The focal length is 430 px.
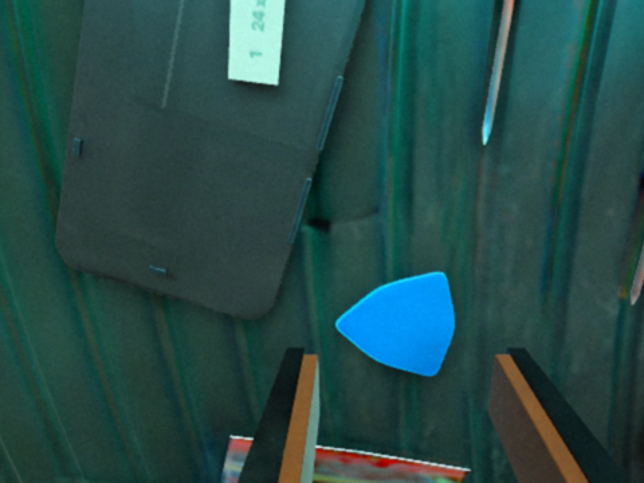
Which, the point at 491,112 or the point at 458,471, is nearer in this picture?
the point at 491,112

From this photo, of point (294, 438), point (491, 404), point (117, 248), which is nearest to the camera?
point (294, 438)

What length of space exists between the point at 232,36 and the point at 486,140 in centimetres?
6.0

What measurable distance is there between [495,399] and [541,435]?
0.86 inches

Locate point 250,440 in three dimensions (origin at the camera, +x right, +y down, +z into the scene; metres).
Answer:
(-0.020, 0.057, 0.127)

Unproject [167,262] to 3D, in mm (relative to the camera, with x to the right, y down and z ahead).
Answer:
(-39, 5, 114)

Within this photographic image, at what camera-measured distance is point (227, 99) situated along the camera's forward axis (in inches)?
3.98

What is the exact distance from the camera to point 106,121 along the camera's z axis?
104 millimetres

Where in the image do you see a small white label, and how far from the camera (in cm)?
(252, 26), 9.4 cm

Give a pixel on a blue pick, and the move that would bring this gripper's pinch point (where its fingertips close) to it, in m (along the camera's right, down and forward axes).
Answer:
[416, 329], offset (0.007, -0.007, 0.022)

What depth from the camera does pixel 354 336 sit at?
0.117 metres

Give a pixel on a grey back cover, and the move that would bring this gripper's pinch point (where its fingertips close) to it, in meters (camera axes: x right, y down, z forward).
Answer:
(150, 199), offset (-0.059, -0.041, 0.016)

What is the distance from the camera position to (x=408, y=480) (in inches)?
5.10

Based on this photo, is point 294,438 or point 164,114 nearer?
point 294,438

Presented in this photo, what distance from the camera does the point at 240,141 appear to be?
10.3 centimetres

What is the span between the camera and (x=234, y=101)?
0.331ft

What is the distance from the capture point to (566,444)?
64 millimetres

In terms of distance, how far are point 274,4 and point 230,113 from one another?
0.025 metres

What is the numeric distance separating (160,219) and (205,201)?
0.013 meters

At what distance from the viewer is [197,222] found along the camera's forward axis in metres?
0.110
